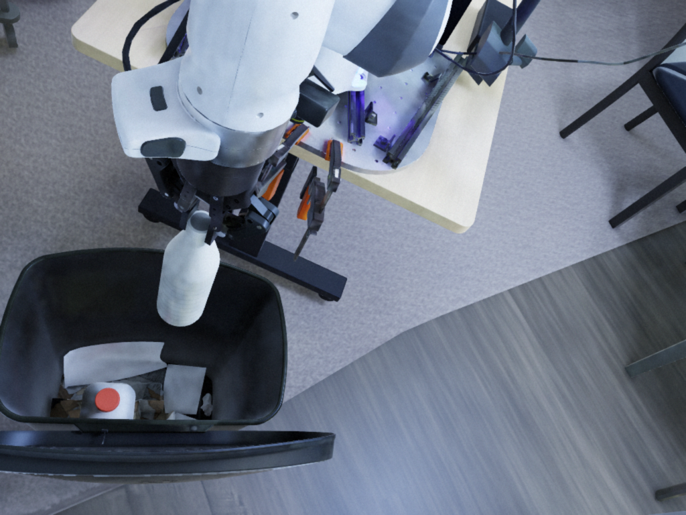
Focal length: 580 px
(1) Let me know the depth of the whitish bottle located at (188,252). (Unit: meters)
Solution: 0.63
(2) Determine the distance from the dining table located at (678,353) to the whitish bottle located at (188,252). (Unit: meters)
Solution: 1.60
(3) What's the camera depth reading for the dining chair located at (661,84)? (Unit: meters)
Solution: 1.90
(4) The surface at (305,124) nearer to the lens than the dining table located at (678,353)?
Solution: Yes.
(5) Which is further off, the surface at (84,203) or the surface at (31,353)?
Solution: surface at (84,203)
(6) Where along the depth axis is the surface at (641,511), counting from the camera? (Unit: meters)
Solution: 1.65
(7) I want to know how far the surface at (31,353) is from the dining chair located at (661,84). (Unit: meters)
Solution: 1.96
